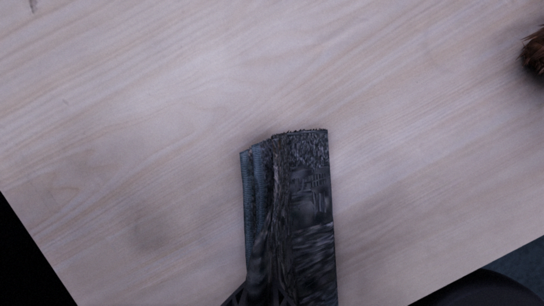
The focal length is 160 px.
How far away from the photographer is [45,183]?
138mm

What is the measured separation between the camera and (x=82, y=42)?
0.429 ft

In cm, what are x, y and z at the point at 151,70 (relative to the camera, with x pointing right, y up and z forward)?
(-9.9, 6.8, 13.2)

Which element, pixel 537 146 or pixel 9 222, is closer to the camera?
pixel 537 146

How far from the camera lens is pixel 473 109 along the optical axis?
0.445 feet

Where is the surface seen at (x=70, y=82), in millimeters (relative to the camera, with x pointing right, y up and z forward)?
(-166, 58, 133)

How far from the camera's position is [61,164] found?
5.39 inches

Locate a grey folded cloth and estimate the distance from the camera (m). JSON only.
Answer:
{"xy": [299, 164], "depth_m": 0.119}

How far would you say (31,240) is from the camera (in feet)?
2.188

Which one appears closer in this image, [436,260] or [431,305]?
[436,260]

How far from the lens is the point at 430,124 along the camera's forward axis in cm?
13.6

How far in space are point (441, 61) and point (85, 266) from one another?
0.353 meters

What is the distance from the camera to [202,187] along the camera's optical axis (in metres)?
0.139

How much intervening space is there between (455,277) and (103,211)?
1.039ft

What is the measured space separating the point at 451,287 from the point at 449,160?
1.445ft

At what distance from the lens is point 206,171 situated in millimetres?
138

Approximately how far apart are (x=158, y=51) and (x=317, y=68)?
131 mm

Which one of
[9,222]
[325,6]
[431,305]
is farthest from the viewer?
[9,222]
